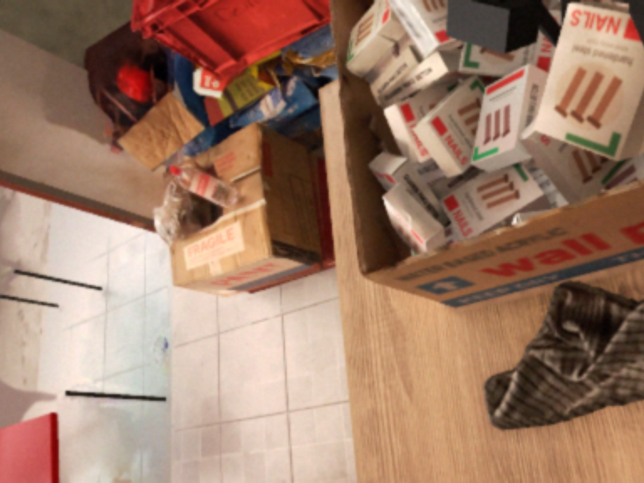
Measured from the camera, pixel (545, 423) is 27 inches away.
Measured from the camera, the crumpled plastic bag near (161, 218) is 76 inches away.
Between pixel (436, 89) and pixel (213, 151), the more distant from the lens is pixel (213, 151).
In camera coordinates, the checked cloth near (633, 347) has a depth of 25 inches.
